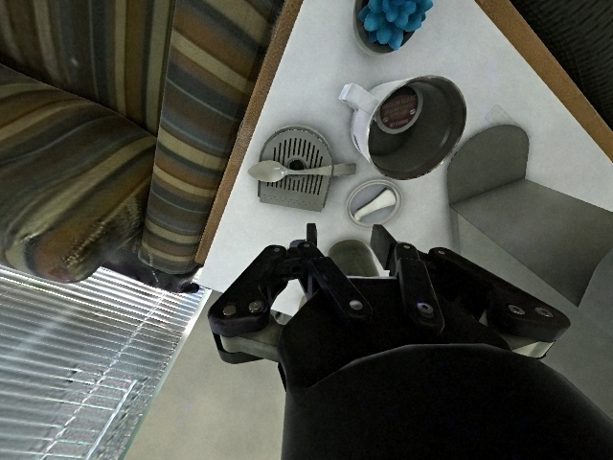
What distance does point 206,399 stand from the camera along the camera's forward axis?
607 mm

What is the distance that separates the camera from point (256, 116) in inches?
11.54

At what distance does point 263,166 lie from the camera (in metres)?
0.270

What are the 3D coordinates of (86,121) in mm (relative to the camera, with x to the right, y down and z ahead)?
(-452, -224, 396)

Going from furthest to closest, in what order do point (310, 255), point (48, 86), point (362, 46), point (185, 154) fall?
1. point (48, 86)
2. point (185, 154)
3. point (362, 46)
4. point (310, 255)

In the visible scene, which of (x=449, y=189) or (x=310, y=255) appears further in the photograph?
(x=449, y=189)

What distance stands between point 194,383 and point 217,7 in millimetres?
894

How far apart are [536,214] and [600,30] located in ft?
0.819

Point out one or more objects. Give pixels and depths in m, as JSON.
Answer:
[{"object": "white container", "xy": [438, 131], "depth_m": 0.209}, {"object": "silver spoon", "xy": [267, 172], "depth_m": 0.277}]

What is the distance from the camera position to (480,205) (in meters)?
0.296

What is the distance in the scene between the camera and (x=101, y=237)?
0.348 m

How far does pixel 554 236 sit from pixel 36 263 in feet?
2.314

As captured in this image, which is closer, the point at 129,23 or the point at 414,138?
the point at 414,138

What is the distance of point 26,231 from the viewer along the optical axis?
0.950 ft

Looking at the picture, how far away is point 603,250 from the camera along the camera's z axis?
0.189 metres

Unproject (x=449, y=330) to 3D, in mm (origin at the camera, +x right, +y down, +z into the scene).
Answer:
(52, 36, 70)

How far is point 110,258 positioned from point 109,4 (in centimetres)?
70.1

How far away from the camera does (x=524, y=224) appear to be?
24.3cm
